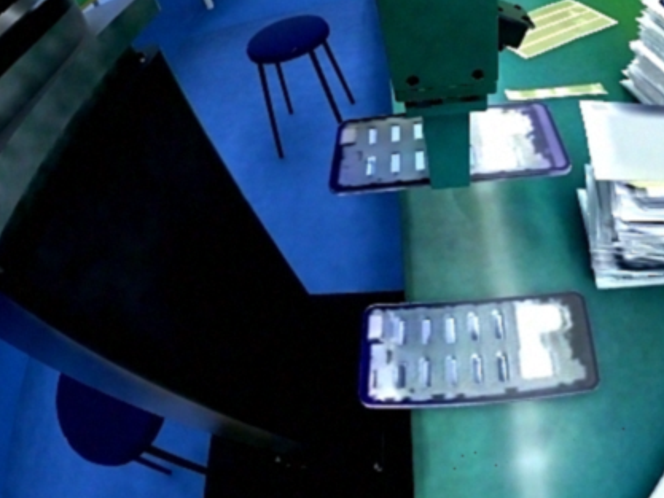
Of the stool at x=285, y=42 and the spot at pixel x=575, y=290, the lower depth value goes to the spot at pixel x=575, y=290.
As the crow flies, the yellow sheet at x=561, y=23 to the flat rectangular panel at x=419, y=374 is 50.9 cm.
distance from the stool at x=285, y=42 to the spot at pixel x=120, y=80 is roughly 122.4 cm
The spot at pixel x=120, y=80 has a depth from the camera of 15.6 cm.
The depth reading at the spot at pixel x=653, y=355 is 21.7 cm.
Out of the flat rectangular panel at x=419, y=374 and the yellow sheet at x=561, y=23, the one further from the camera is the yellow sheet.
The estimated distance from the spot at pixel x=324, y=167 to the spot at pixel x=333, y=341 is 112.3 cm.
